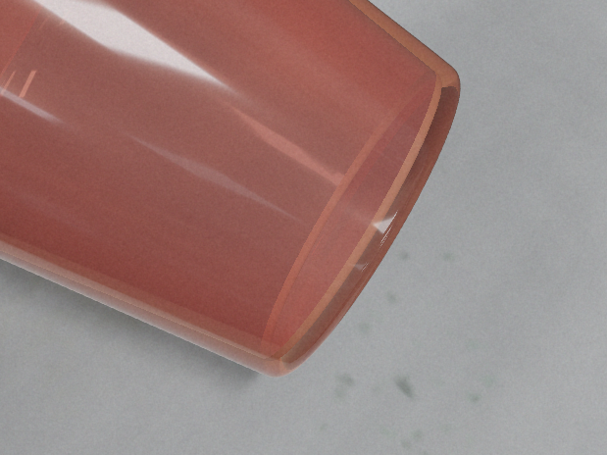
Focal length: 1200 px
What's the depth of point 414,259 in this frame (cm)? Return JSON.
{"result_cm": 23.0}

Point 462,96 and point 351,413: which is further from the camera? Return JSON.
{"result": "point 462,96"}

distance from camera to point 544,343 (cm)? Return JSON.
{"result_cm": 23.0}

Determine whether point 7,446 or point 494,322 is closer to the camera. Return JSON.
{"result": "point 7,446"}

Depth of point 209,363 from the viewer (cm)? Return JSON.
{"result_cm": 21.0}

Can you estimate how far point 414,259 is from point 351,413 (cm)? Return JSON.
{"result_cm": 3.5}

what's the real distance point 494,322 to point 7,446
I need it in cm. Return JSON.
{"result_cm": 9.3}

Work out how far point 209,363 is from point 462,96. I need it in cm. Return JSON.
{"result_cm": 8.2}

